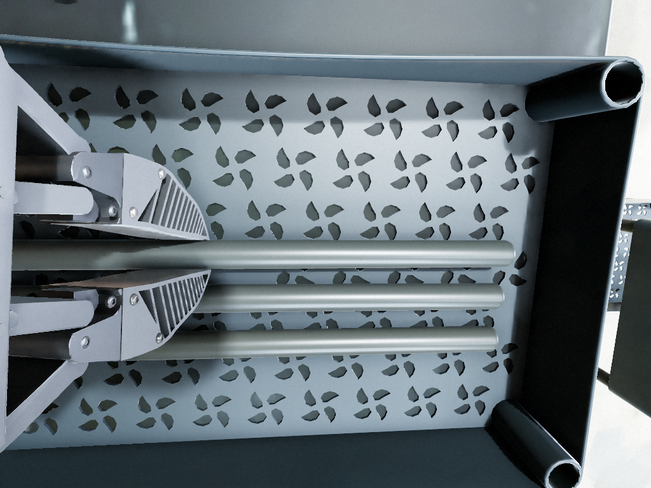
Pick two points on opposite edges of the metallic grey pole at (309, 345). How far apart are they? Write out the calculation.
Physical span ≈ 1.3 cm
Edges: (309, 328), (309, 356)
Span in pixels = 356 - 328 = 28 px
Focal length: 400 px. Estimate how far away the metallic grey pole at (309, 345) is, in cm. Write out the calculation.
Depth = focal length · physical span / span in pixels = 400 · 1.3 / 28 = 18.6 cm
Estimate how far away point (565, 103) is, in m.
0.170
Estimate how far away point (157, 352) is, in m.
0.187
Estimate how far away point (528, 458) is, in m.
0.193
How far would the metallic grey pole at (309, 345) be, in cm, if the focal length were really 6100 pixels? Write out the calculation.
Depth = focal length · physical span / span in pixels = 6100 · 1.3 / 28 = 283.2 cm
